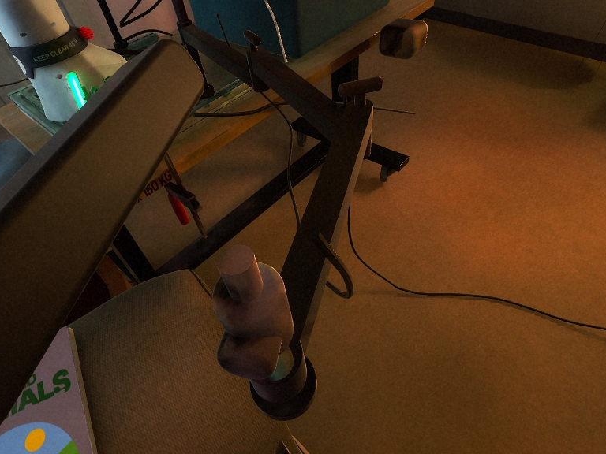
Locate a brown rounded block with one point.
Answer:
[408, 36]

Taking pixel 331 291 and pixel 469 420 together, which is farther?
pixel 331 291

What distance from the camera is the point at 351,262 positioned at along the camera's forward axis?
1.336m

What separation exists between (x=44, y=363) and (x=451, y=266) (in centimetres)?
121.5

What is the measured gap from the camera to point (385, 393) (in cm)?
102.2

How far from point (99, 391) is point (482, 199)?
58.77 inches

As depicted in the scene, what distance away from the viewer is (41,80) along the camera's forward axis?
649 millimetres

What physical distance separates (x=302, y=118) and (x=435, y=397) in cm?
134.2

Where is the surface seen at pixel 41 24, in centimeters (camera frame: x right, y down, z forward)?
(-45.4, -35.1, 59.8)

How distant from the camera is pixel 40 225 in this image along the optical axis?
9.1 cm

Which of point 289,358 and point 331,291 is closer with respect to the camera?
point 289,358

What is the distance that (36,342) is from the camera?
0.084m

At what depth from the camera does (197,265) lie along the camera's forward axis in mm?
1205

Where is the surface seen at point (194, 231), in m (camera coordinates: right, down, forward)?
(-0.464, 0.019, 1.505)

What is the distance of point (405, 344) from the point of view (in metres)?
1.114

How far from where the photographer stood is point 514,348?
108.4cm

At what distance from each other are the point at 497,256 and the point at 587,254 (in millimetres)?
288
